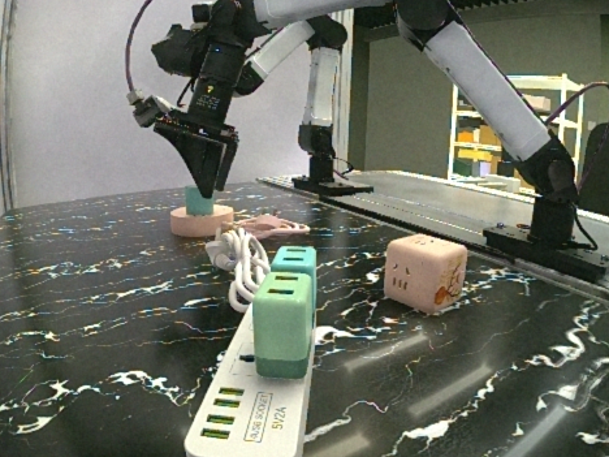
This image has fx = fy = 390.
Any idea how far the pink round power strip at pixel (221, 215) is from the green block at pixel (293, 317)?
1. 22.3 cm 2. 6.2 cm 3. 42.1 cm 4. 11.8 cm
3
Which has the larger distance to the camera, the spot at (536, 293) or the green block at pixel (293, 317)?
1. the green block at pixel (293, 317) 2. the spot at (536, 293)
2
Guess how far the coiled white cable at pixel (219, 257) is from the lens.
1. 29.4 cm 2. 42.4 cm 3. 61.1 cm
2
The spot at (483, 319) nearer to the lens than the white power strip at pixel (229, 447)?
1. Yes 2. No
2
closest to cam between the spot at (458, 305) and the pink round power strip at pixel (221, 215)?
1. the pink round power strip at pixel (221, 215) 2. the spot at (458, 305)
2
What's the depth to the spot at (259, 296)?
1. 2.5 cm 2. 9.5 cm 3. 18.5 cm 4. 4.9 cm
3
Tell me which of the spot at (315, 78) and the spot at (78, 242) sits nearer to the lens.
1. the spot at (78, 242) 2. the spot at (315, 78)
1
